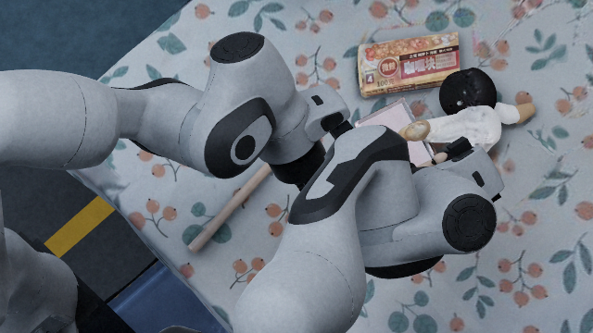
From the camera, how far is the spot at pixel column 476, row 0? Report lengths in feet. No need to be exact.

8 feet

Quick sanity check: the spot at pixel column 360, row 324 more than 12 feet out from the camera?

no

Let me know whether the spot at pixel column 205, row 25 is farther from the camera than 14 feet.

no

